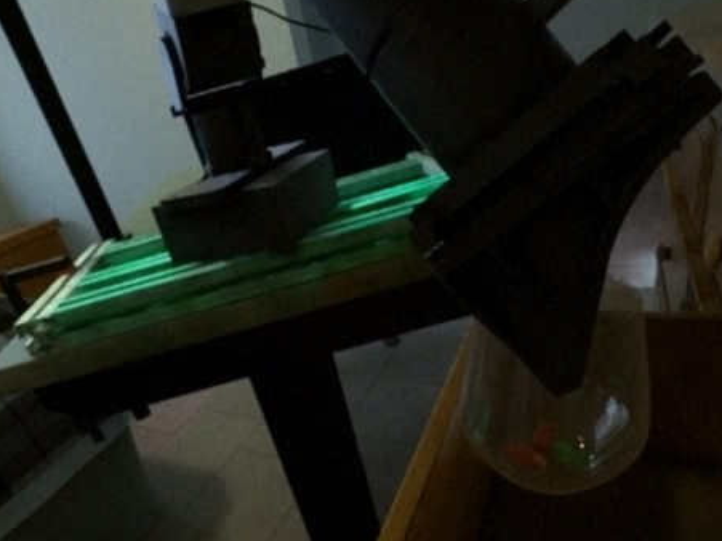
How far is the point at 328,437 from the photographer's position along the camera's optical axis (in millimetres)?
554

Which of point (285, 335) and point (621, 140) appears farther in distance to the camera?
point (285, 335)

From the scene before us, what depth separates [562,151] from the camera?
176 millimetres

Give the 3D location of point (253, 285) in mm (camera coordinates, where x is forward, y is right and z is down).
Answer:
(467, -106, 17)

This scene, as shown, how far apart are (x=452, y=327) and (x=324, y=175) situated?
1440 mm

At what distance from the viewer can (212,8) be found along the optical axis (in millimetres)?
431

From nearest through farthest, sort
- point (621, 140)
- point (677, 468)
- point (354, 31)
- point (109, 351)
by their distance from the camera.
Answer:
point (621, 140), point (354, 31), point (677, 468), point (109, 351)

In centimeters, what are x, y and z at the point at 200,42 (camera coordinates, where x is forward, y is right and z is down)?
(41.9, -13.5, -18.4)

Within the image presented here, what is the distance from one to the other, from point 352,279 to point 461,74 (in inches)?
12.35

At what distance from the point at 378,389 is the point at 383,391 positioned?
0.020m

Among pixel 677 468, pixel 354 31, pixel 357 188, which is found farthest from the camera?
pixel 357 188

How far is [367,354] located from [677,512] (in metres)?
1.489

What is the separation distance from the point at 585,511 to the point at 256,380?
32.0 centimetres

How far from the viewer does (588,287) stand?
0.202 m

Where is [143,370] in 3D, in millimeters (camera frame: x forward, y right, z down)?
(471, -225, 103)

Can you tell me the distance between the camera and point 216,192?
41.1cm

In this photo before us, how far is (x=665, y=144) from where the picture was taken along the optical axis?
16.8 cm

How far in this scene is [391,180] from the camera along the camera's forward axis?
66.3 cm

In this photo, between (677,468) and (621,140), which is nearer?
(621,140)

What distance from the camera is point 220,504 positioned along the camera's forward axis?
4.008ft

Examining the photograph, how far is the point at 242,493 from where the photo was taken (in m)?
1.248

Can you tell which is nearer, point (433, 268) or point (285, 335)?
point (433, 268)

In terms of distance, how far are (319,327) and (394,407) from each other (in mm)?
1070
